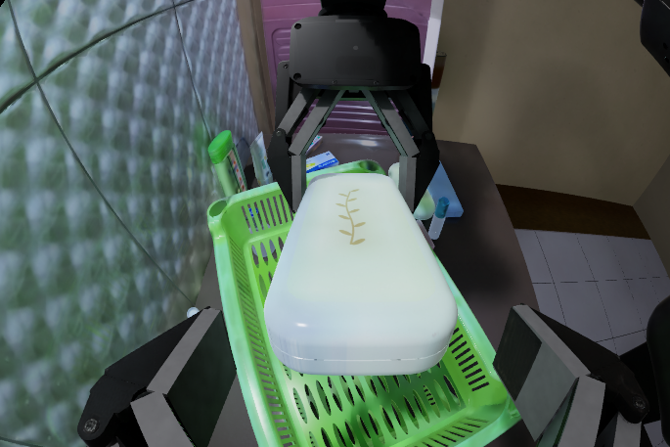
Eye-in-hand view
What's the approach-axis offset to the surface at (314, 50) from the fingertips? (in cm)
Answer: 8 cm
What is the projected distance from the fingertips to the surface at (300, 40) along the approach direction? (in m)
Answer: 0.08 m
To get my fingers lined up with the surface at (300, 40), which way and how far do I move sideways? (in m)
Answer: left 0.03 m
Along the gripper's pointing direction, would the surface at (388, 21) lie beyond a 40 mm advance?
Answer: yes
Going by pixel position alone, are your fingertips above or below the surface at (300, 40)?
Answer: below
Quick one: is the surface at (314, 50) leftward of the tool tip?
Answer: yes
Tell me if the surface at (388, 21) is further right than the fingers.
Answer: yes
